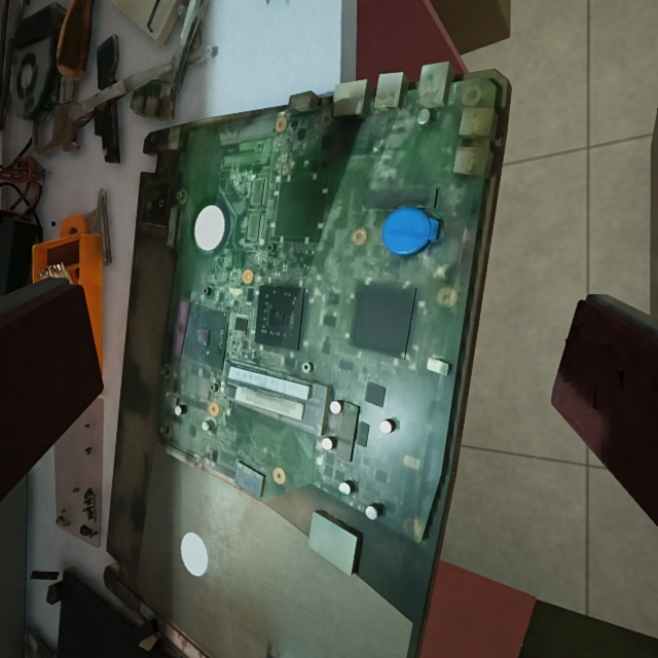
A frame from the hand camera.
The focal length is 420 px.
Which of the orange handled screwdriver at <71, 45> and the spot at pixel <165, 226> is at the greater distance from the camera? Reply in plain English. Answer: Out of the orange handled screwdriver at <71, 45> and the spot at pixel <165, 226>, the one further from the camera is the orange handled screwdriver at <71, 45>.
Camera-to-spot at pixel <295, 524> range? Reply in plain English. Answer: The camera is separated from the spot at pixel <295, 524> by 0.235 m.
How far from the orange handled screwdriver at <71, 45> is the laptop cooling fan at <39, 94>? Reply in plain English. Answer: distance from the laptop cooling fan at <39, 94> to the orange handled screwdriver at <71, 45> is roughly 0.075 m
